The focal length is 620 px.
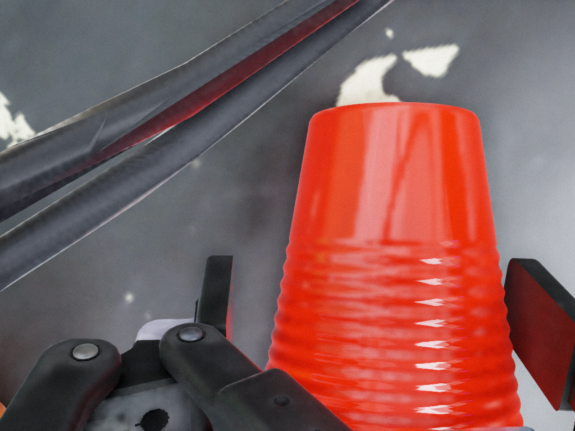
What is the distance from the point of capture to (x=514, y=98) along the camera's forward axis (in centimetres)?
18.2

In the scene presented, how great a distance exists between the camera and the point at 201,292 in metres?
0.140

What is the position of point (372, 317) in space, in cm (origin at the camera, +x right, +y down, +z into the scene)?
(1.8, 2.2, 13.1)

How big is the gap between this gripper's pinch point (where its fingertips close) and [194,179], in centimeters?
5.7

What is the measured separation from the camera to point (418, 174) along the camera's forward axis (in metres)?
0.136

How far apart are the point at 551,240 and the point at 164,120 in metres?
0.158

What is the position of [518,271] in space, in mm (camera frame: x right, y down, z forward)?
(59, 15, 159)

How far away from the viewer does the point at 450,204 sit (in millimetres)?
137

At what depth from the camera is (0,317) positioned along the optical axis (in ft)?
0.606

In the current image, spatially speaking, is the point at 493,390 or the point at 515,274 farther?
the point at 515,274

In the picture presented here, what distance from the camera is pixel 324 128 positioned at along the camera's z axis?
0.148m

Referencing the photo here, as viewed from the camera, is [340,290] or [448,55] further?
[448,55]

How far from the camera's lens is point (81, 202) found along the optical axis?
65mm

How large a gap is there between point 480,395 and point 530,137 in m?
0.087

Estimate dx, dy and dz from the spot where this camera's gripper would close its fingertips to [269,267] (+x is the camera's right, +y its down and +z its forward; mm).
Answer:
(-27, -2, 13)

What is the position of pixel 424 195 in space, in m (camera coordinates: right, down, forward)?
(0.030, -0.004, 0.135)

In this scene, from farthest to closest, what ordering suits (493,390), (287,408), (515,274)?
(515,274) → (493,390) → (287,408)

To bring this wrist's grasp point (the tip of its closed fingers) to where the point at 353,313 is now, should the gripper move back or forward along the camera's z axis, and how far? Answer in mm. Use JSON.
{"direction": "back", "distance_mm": 41}

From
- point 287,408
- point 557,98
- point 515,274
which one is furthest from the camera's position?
point 557,98

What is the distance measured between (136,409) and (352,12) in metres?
0.079

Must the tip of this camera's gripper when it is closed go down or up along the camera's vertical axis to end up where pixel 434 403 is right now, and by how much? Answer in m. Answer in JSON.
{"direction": "down", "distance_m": 0.021}

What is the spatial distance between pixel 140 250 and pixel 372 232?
0.260 ft

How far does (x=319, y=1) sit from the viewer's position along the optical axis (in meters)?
0.064

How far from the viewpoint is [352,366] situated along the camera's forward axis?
13.1cm

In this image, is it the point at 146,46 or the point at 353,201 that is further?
the point at 146,46

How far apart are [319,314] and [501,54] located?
0.323 feet

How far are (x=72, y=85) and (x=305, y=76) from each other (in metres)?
0.067
